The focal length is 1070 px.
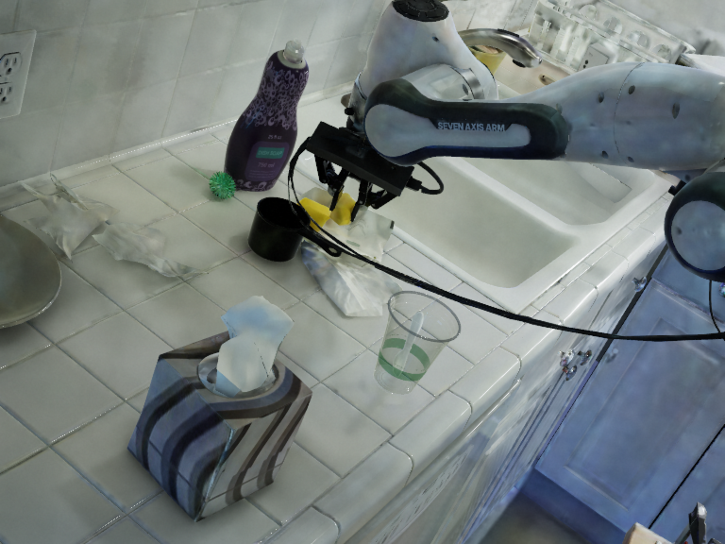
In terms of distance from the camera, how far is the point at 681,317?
91.33 inches

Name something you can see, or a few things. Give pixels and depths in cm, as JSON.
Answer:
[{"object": "white tissue", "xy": [260, 339], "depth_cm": 105.1}, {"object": "yellow block", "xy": [346, 210], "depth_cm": 151.0}, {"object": "striped tissue box", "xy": [169, 435], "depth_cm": 105.2}, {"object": "purple soap bottle", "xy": [262, 119], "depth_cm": 154.1}, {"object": "crumpled white tissues", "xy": [136, 246], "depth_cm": 137.8}, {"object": "clear cup", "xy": [400, 367], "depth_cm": 129.7}]

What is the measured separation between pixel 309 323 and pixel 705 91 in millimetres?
587

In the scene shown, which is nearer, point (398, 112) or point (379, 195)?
point (398, 112)

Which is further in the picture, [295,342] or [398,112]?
[295,342]

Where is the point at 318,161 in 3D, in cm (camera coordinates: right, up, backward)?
(-6.0, 15.1, -147.0)

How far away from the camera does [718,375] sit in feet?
7.617

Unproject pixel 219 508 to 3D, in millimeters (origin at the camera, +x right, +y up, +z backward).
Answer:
(-143, -236, -1072)

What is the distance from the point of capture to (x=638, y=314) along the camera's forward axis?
2.369m

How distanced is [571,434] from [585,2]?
1.033 m

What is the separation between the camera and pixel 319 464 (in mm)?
1185

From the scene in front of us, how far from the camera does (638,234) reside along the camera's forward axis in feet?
6.471

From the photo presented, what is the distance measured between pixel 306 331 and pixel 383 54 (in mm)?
361

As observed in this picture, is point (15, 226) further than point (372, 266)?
No

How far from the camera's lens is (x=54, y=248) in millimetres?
1331

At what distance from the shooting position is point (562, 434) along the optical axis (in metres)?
2.568

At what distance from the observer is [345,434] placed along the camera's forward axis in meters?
1.239

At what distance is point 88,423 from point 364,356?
1.282 feet
